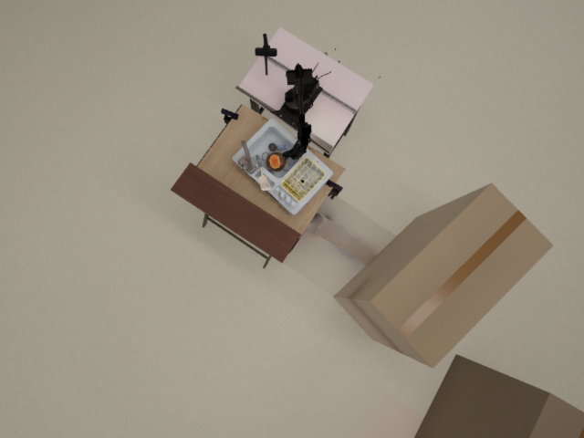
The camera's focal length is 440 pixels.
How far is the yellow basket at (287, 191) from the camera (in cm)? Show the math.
Actual size ≈ 18.8 cm
Edge pixels: (289, 194), (317, 164)
Size in pixels = √((317 - 289)² + (194 - 164)²) = 41 px
Distance = focal length · actual size / size in pixels = 440 · 18.8 / 41 = 201.8 cm
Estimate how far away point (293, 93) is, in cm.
203.7
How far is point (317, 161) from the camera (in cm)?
199.2
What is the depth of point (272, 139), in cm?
206.3
